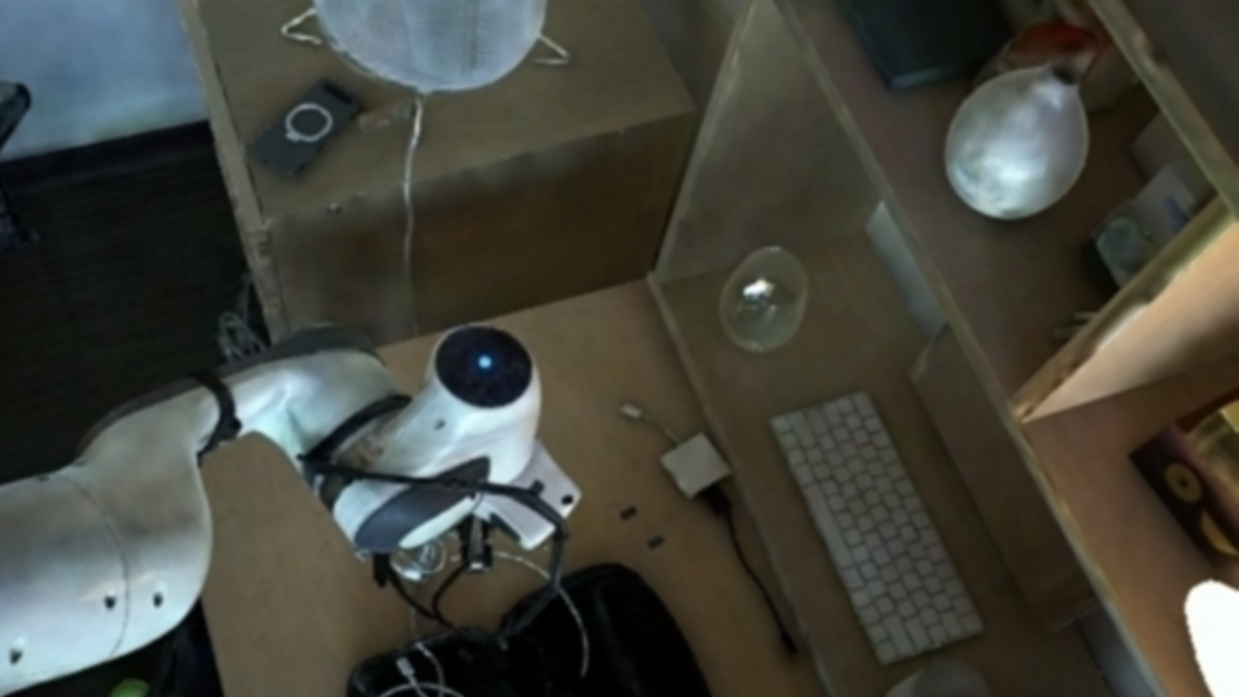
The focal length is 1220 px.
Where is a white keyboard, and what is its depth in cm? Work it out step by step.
Pixel: (882, 507)
Edge pixels: (820, 403), (932, 648)
Size in pixels = √((932 - 820)² + (648 - 403)²) = 269 px
Physical size ≈ 27.4 cm
Depth = focal length × physical size / size in pixels = 1220 × 27.4 / 269 = 124.3 cm
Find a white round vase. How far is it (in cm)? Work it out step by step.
Pixel: (1027, 137)
Edge pixels: (1000, 76), (1041, 210)
Size in pixels = √((1041 - 1000)² + (210 - 76)²) = 140 px
Physical size ≈ 9.3 cm
Depth = focal length × physical size / size in pixels = 1220 × 9.3 / 140 = 81.0 cm
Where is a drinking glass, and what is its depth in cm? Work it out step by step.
Pixel: (756, 318)
Edge pixels: (741, 347), (788, 252)
Size in pixels = √((788 - 741)² + (347 - 252)²) = 106 px
Physical size ≈ 11.1 cm
Depth = focal length × physical size / size in pixels = 1220 × 11.1 / 106 = 127.8 cm
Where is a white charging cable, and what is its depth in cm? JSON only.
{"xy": [400, 659], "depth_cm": 115.5}
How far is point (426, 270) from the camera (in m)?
1.640
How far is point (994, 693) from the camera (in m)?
1.194
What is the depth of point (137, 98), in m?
2.121
